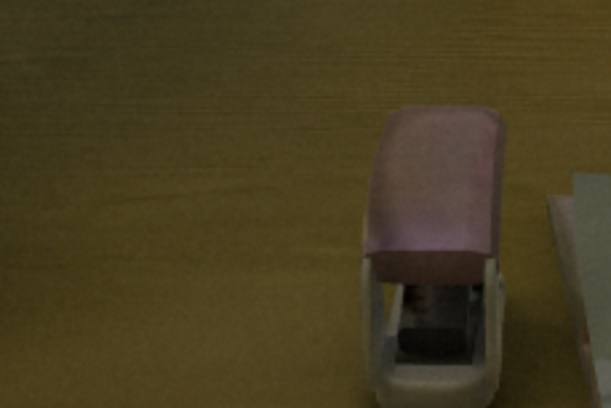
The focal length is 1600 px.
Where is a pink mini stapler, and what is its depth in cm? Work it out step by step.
Position in the image: (425, 254)
Edge pixels: (360, 262), (498, 264)
Size in the image = sqrt((498 - 360)**2 + (264 - 262)**2) = 138 px
Physical size ~ 2.6 cm
Depth = focal length * physical size / size in the image = 1600 * 2.6 / 138 = 30.1 cm
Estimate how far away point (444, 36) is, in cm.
58.7
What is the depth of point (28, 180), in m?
0.446
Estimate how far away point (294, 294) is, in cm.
36.1
